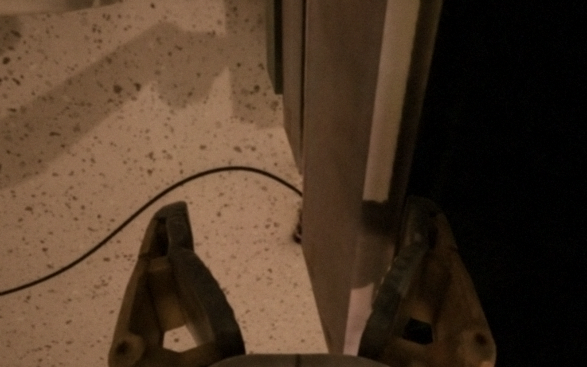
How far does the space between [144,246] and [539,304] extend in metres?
0.240

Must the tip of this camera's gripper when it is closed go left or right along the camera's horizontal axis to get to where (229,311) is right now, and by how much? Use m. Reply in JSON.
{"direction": "left", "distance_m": 0.019}

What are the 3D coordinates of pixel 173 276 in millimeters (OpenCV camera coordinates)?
(-41, 32, 136)

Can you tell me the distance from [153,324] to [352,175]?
98mm

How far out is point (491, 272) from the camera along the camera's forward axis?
26.0 cm

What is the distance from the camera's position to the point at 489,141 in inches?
11.79

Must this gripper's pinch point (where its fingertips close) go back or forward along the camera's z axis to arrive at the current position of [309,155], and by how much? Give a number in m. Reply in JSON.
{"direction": "forward", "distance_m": 0.086}

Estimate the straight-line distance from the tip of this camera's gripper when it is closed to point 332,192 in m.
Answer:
0.033

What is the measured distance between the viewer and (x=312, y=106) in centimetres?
24.9

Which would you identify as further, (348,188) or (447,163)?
(447,163)

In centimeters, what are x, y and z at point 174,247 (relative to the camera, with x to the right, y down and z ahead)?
(-4.1, 2.2, 13.7)

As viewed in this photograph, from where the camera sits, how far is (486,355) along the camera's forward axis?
97 millimetres

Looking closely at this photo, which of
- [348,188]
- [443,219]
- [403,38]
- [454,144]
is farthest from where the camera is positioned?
[454,144]

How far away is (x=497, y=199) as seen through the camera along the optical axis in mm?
329

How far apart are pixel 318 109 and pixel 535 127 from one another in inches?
7.09

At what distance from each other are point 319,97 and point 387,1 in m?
0.107

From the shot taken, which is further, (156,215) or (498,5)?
(498,5)

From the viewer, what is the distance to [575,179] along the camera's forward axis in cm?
33.4

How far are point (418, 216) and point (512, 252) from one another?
164 millimetres

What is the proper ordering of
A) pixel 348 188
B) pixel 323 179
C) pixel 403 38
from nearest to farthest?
pixel 403 38, pixel 348 188, pixel 323 179

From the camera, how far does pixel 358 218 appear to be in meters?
0.169

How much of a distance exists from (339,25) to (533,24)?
15.9cm

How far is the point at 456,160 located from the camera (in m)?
0.304

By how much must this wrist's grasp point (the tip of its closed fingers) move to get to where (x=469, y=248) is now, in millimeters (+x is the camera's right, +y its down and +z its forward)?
(121, 36, 94)

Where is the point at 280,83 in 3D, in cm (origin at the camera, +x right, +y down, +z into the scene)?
(-2.0, -15.8, 62.8)

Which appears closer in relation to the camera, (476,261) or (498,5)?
(498,5)

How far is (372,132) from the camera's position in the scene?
146mm
